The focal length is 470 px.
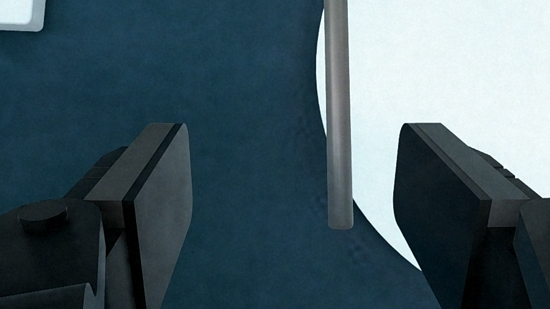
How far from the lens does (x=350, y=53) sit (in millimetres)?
202

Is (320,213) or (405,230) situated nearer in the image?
(405,230)

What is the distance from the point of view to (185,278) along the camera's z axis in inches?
8.37

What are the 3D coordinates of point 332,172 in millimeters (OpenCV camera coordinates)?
(13, 4, 110)

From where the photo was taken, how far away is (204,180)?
8.40 inches

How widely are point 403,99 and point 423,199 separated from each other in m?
0.136

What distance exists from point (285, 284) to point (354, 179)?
0.059 metres

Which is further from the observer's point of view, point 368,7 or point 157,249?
point 368,7

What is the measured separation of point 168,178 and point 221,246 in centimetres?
13.8

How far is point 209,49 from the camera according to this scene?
0.214m

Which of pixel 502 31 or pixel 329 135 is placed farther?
pixel 502 31

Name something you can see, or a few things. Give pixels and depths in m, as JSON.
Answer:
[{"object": "thin stick", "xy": [339, 174], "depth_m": 0.109}]

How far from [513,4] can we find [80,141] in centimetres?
20.4

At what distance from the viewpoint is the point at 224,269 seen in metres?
0.213

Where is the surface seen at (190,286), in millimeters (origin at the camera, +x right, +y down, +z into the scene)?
(-38, 59, 212)

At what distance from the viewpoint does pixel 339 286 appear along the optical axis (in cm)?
21.3

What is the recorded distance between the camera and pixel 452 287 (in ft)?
0.230

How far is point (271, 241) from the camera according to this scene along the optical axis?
213 mm
